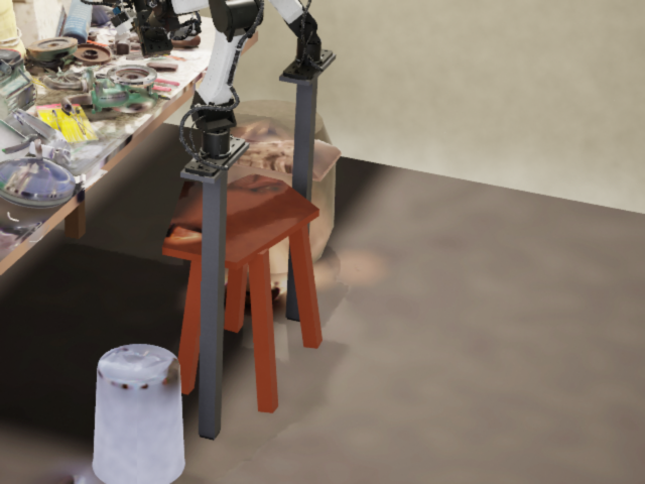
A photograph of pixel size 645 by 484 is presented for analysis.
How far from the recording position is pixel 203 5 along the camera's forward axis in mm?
3554

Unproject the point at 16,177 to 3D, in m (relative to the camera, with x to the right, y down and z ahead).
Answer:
(-0.640, -0.134, 3.460)

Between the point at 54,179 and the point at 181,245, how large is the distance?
1.877ft

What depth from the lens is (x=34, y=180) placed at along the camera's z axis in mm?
3459

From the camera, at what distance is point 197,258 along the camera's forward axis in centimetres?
395.8

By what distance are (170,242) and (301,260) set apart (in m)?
0.420

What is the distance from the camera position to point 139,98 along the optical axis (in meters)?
3.942

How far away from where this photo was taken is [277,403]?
4155 mm

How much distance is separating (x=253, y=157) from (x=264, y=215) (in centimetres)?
37.6

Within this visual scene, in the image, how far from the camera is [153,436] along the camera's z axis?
3.786 meters

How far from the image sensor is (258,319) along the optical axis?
13.275 feet

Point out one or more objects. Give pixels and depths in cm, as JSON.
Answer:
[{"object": "orange-red stool", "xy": [256, 227], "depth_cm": 407.7}, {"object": "upturned bucket", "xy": [138, 442], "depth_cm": 378.2}, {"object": "rusty round flange", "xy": [53, 49], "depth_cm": 408.6}, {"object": "green pump housing", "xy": [132, 78], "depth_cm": 395.2}, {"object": "blue-grey round dome", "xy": [34, 190], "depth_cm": 345.1}, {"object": "rusty round cover", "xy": [86, 52], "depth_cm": 420.7}]

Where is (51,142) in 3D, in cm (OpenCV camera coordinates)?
(-59.8, -22.0, 365.4)

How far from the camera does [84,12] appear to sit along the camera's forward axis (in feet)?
14.079

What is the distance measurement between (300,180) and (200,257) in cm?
50.4

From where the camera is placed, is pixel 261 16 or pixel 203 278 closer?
pixel 261 16

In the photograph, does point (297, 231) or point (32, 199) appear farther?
point (297, 231)

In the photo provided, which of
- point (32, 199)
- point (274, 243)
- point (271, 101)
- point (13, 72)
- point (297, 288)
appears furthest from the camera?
point (271, 101)
